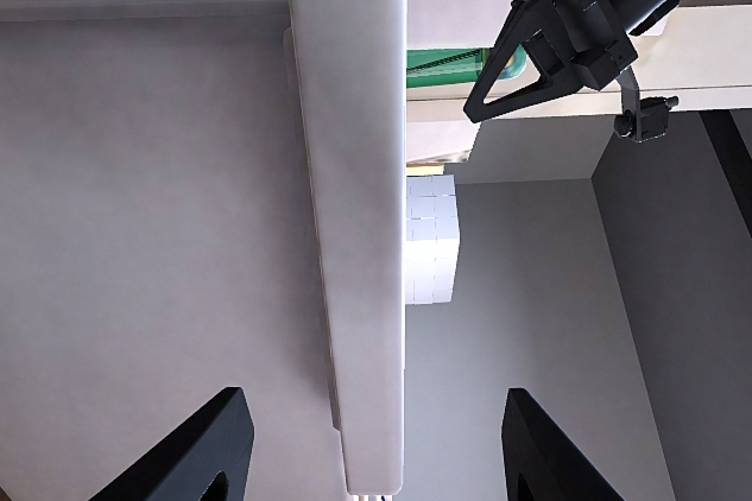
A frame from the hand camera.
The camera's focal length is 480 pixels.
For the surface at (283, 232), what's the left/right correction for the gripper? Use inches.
1.1 inches to the left
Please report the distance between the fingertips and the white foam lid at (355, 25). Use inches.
around 2.6 inches
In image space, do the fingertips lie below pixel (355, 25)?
yes
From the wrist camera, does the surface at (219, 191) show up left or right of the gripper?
left
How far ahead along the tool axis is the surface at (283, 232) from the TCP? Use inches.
around 2.1 inches
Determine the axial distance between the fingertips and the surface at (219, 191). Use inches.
around 2.1 inches
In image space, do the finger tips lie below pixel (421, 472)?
no
